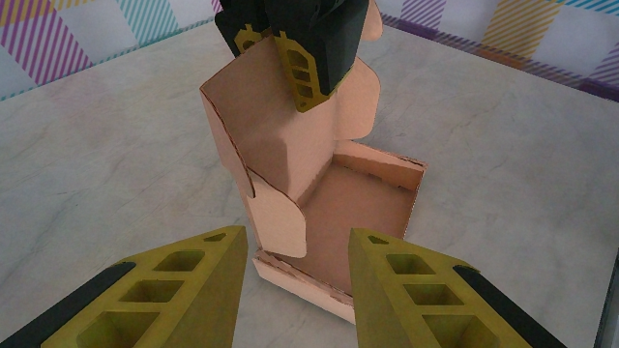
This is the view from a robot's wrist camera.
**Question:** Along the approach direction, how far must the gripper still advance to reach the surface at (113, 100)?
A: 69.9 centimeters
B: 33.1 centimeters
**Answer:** B

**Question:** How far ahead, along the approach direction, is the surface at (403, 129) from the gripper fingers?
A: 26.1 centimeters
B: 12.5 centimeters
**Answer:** A

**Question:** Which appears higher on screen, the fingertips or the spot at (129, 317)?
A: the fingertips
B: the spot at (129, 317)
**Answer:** A

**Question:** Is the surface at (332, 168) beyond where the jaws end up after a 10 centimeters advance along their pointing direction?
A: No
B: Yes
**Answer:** B

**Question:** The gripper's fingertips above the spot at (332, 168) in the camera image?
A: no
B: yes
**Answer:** A

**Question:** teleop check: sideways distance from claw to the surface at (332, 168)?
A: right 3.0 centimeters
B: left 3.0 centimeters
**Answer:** A

